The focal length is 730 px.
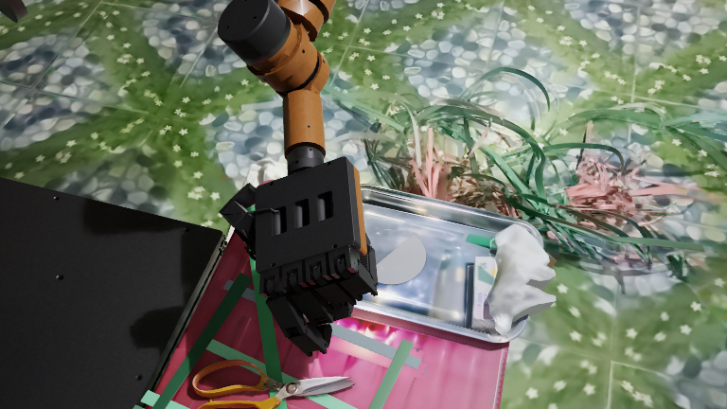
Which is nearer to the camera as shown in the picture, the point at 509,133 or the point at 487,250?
the point at 487,250

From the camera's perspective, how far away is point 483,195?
1656 millimetres

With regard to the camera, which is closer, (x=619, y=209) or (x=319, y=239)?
(x=319, y=239)

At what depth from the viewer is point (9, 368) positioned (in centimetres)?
103.4

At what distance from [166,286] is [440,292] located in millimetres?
423

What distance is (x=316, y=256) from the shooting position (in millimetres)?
796

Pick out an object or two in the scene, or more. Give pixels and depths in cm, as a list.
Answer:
- grey half disc (393,269): 102.3 cm
- small white box (483,277): 98.8 cm
- yellow handled scissors (309,388): 90.9 cm
- white crumpled rag (515,249): 100.0 cm

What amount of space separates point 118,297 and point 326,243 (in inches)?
18.02

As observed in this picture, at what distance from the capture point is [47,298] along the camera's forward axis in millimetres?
1104

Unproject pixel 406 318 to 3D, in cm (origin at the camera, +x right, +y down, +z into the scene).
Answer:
(5.7, 15.0, 95.8)

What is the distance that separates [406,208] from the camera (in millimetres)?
1089

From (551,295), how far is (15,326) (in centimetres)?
77.1

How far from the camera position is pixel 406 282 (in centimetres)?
101.1

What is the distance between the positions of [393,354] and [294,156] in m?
0.289

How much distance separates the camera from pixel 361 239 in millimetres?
806

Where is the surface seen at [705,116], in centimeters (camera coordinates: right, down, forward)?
(84.6, -21.6, 180.1)

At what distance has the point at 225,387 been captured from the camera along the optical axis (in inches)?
35.65

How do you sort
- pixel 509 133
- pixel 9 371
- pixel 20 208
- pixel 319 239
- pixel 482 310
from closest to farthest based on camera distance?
pixel 319 239
pixel 482 310
pixel 9 371
pixel 20 208
pixel 509 133
